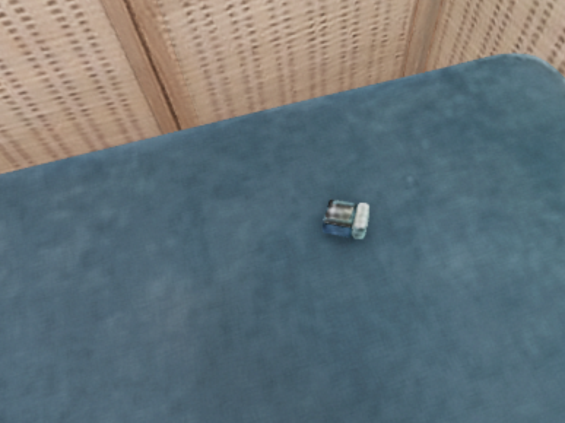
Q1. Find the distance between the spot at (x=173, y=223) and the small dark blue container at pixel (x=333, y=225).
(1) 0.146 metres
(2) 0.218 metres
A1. 1

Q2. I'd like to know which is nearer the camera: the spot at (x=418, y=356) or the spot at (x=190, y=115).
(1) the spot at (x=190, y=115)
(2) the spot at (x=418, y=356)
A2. 2

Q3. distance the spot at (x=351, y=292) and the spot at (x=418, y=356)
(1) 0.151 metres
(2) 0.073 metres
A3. 2

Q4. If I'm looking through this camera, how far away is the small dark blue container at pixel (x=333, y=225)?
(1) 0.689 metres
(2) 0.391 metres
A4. 2

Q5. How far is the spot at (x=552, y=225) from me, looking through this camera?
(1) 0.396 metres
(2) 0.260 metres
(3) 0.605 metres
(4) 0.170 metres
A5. 1

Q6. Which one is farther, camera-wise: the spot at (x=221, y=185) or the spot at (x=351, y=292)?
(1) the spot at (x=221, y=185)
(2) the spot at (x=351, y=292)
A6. 1

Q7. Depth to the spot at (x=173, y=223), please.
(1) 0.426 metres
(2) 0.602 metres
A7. 1

